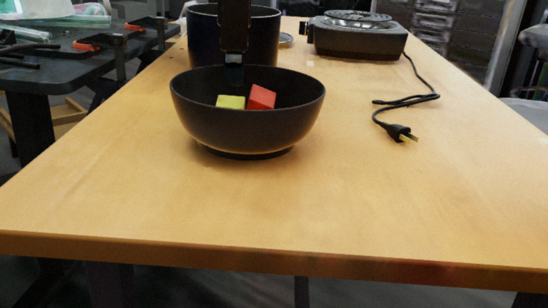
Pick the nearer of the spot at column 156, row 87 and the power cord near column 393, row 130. the power cord near column 393, row 130
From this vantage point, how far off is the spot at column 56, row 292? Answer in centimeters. 113.1 centimeters
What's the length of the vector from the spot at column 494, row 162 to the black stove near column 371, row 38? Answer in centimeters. 43.9 centimeters
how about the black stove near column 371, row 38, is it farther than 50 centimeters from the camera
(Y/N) Y
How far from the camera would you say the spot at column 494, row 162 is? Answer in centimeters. 48.7 centimeters
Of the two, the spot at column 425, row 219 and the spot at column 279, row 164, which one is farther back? the spot at column 279, row 164
